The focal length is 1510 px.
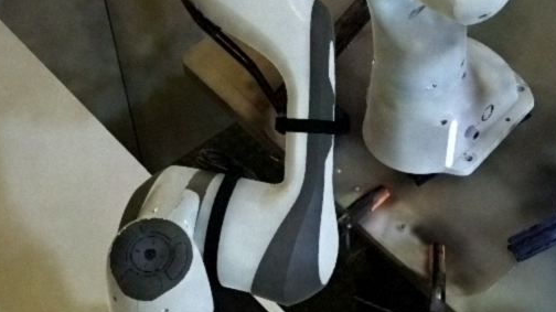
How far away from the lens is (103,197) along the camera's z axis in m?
1.87

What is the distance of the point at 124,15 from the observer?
8.954 ft

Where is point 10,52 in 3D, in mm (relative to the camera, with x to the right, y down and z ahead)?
(-360, -139, 2038)

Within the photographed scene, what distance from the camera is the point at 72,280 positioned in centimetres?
179.2

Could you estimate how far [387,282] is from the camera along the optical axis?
2072 mm

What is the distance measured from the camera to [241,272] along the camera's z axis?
4.223 feet

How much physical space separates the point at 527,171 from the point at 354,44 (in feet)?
1.03

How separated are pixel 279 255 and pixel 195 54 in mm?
889

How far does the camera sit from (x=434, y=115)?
6.025 ft

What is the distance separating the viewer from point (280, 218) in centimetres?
127.6

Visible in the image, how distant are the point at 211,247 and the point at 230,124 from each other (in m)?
1.86

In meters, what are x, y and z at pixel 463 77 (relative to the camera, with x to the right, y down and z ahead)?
(0.224, -0.094, 1.835)

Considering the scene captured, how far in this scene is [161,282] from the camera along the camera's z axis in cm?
121.5

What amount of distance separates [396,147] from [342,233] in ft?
0.41

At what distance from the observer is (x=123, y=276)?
122.1cm

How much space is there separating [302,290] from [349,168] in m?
0.68

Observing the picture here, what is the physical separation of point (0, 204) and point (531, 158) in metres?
0.68

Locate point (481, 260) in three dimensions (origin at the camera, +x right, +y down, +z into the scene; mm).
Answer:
(249, 128, 1858)
